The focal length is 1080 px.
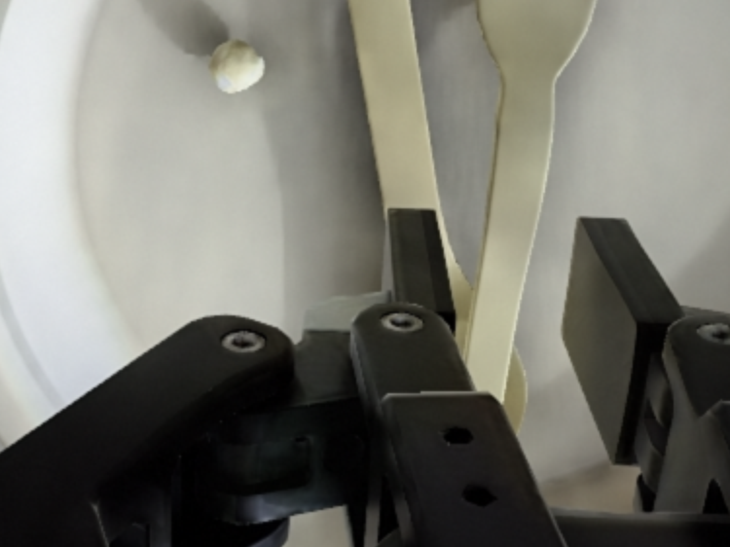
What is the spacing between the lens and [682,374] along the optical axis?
0.122 metres

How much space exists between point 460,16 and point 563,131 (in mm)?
32

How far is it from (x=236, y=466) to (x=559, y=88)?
125mm

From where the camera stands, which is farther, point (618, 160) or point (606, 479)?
point (606, 479)

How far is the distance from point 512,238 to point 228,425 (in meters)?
0.110

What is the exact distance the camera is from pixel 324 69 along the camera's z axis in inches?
8.54

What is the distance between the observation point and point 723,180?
0.753ft

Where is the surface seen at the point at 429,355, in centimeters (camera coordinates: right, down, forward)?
(0.7, 0.9, 12.1)

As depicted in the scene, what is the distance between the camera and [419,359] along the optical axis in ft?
0.392

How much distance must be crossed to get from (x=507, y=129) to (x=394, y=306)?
8.7 cm

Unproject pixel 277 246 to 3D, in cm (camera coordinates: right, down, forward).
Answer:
(-1.9, -0.6, 23.3)

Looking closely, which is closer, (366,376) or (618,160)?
(366,376)

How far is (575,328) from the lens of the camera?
0.552ft

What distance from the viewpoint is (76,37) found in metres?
0.212

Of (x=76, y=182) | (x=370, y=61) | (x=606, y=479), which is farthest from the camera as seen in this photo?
(x=606, y=479)

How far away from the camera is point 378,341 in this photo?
12.3 centimetres

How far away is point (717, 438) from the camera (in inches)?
4.14
